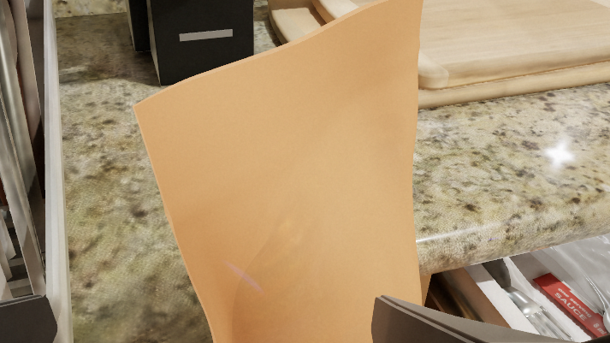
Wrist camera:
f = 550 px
pixel column 589, row 162 lateral displacement from the jaws (millimetres; positive means right) = +262
the red sachet left or right of hand = right
closest to claw, pixel column 476, row 96 or pixel column 1, row 12 = pixel column 1, row 12
fingertip plane to the red sachet (millimetres) = 237
axial distance tip to pixel column 589, row 162 (millimetres) = 279
